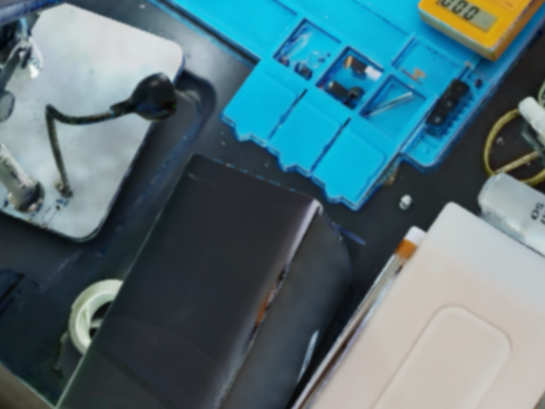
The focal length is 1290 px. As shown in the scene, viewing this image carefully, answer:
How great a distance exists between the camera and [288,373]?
0.815 metres

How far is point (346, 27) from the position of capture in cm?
93.7

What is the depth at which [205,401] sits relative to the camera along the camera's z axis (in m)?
0.713

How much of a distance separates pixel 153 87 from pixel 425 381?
0.238 metres

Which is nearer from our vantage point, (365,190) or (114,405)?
(114,405)

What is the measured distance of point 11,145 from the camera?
93.7 cm

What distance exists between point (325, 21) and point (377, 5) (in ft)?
0.130

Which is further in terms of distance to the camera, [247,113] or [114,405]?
[247,113]

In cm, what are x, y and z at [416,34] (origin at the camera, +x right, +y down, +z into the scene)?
(10.3, -12.2, 92.1)

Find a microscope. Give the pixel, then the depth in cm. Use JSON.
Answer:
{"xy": [39, 166], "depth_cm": 92.7}

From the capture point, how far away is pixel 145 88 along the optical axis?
0.789m

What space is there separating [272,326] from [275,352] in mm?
29

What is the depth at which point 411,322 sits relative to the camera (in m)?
0.768

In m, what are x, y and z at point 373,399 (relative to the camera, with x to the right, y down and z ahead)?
(0.059, 0.113, 0.758)

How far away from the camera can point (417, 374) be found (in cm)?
75.7

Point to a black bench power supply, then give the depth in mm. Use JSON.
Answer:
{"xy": [275, 277], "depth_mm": 730}

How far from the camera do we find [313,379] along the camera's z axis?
0.788m

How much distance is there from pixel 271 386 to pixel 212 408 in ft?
0.277
